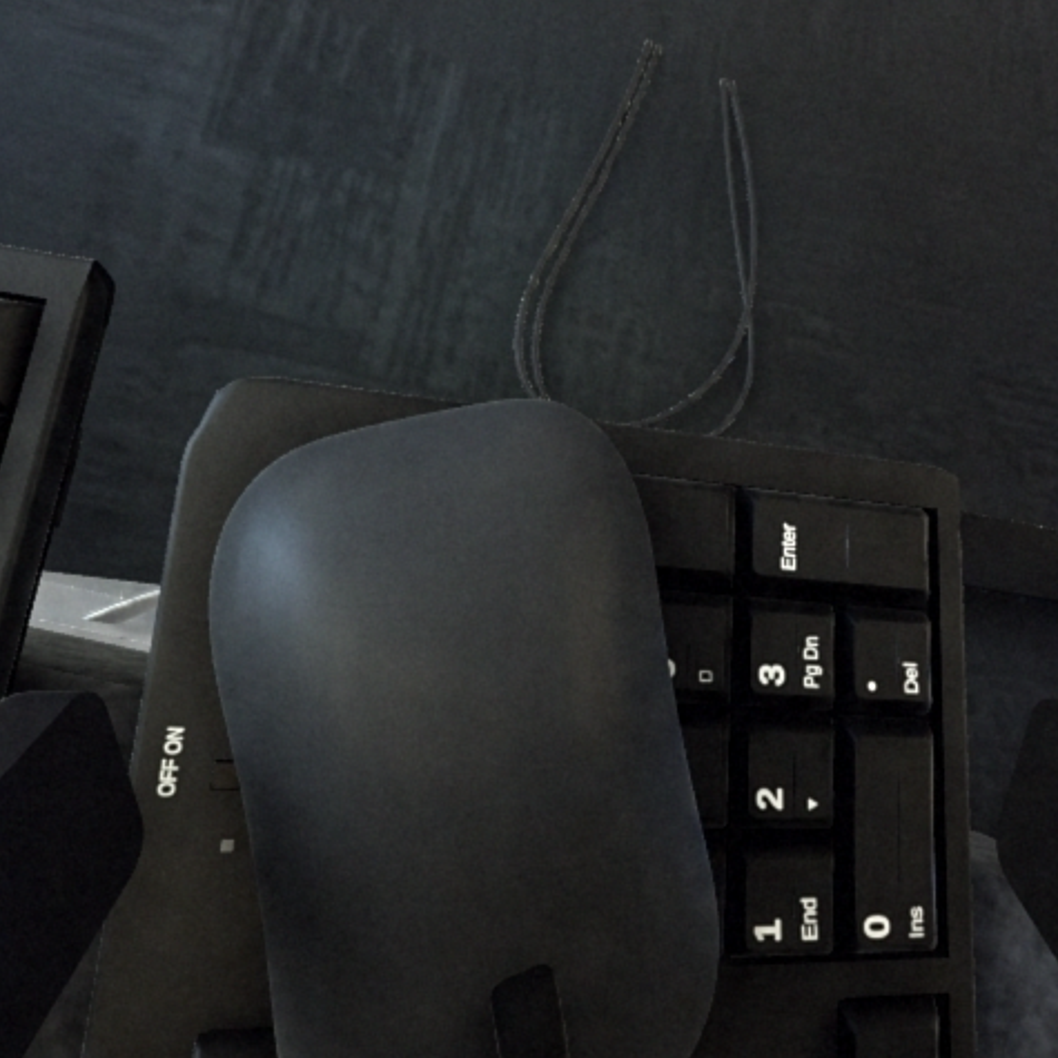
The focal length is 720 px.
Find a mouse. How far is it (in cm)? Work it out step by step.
Pixel: (486, 878)
Edge pixels: (249, 838), (688, 765)
Size in the image = √((688 - 249)² + (838 - 765)²) = 445 px
Physical size ≈ 4.9 cm
Distance = focal length · physical size / size in the image = 720 · 4.9 / 445 = 7.9 cm
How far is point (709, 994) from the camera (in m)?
0.095
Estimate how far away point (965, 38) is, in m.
0.838
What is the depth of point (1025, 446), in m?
0.760
